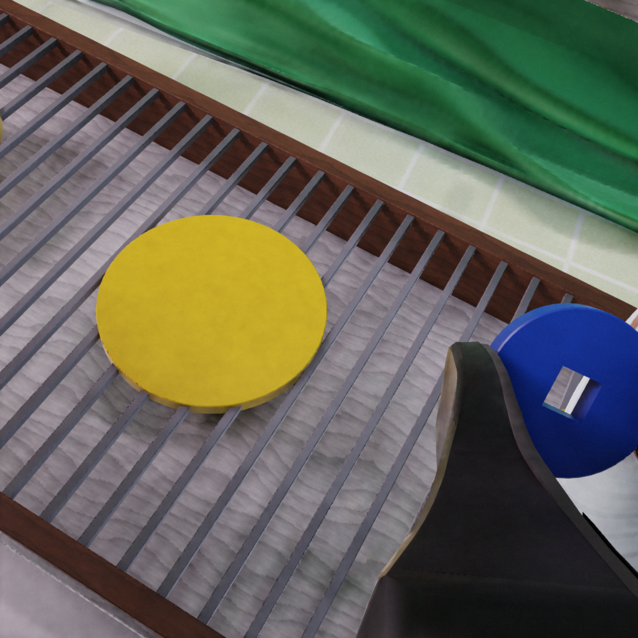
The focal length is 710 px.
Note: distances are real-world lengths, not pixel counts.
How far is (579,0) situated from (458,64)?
0.069 m

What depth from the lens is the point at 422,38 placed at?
370 mm

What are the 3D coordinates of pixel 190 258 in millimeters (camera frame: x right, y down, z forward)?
(-44, -21, 245)

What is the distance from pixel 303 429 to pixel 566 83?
20.6 centimetres

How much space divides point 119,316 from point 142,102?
103mm

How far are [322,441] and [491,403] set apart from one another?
0.527 ft

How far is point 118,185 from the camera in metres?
0.303

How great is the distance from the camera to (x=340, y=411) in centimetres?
25.8

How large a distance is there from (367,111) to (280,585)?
0.923 feet

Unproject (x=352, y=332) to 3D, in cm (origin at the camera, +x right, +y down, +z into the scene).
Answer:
(1.3, 0.5, 27.7)

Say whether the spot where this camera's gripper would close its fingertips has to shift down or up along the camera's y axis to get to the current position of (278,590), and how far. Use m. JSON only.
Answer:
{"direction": "down", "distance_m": 0.062}

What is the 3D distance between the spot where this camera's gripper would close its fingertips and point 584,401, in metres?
0.004

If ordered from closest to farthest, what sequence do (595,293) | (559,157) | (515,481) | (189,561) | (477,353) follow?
(515,481) < (477,353) < (189,561) < (595,293) < (559,157)

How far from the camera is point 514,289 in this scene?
271 millimetres

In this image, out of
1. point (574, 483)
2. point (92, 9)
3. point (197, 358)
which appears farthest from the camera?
point (92, 9)

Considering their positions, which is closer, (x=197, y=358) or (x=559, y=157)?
(x=197, y=358)

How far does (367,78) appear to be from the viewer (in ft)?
1.280

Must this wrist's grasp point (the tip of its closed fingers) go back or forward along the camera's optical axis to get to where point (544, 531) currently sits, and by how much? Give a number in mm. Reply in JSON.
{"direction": "back", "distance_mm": 56}

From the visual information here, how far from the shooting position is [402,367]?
0.234 m

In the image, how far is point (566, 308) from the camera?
0.118 metres

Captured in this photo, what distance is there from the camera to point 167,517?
0.758ft

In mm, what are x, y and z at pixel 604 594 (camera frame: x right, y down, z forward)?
(22, 21, 56)

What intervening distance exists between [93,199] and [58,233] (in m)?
0.022

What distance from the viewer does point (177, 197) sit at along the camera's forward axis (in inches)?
10.30

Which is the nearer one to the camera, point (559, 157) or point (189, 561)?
point (189, 561)

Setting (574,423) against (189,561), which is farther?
(189,561)

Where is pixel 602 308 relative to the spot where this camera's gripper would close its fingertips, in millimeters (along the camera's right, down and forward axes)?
(59, -16, 133)
